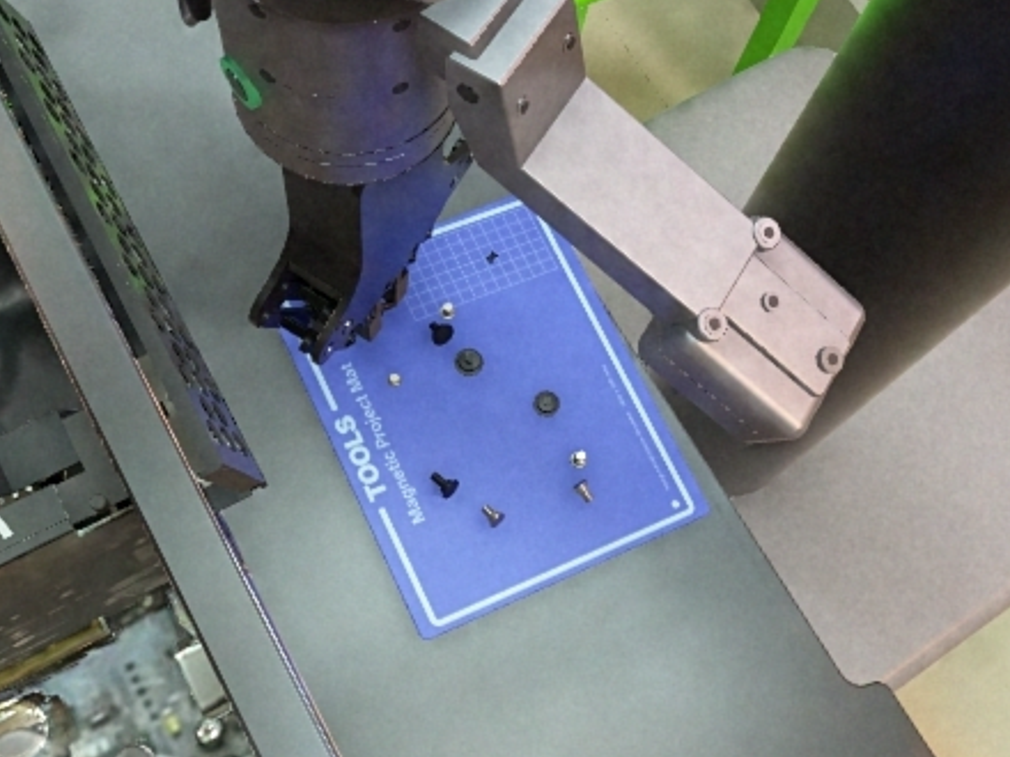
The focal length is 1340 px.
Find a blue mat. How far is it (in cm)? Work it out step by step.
Position in the image: (480, 434)
Edge pixels: (344, 474), (624, 345)
Size in pixels = √((624 - 344)² + (474 - 345)²) = 308 px
Physical size ≈ 11.3 cm
Distance = focal length · physical size / size in pixels = 1340 · 11.3 / 308 = 49.2 cm
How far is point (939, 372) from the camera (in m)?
1.053
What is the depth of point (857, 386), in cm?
72.8
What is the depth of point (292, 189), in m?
0.362
